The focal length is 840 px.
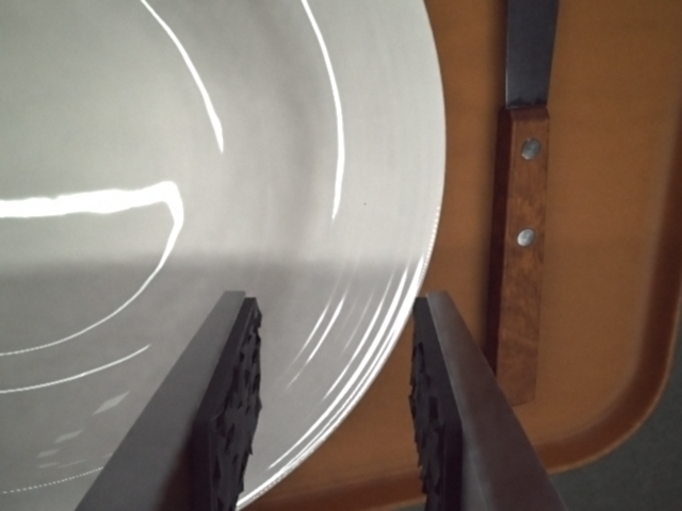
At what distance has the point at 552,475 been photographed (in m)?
1.308

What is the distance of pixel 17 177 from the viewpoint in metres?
0.197

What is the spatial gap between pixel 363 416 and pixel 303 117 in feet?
0.373

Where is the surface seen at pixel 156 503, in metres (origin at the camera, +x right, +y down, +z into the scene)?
(-0.018, 0.024, 0.082)

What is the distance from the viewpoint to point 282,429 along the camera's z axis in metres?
0.219

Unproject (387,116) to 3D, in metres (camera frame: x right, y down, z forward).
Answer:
(0.010, -0.031, 0.188)

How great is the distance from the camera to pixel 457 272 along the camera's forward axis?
0.254 metres

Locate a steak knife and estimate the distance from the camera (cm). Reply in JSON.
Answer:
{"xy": [526, 185], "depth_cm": 23.4}

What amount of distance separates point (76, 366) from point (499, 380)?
0.126 metres

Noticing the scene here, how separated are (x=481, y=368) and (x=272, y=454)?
119mm

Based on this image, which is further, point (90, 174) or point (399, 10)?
point (90, 174)

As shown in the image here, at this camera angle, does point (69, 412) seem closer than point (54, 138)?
No

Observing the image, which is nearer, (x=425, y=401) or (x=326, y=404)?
(x=425, y=401)

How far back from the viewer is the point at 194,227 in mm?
216

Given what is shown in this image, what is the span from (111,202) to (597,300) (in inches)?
6.19

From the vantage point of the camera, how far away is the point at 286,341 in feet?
0.694

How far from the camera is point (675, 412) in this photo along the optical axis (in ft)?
4.341

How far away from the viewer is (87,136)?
0.197m
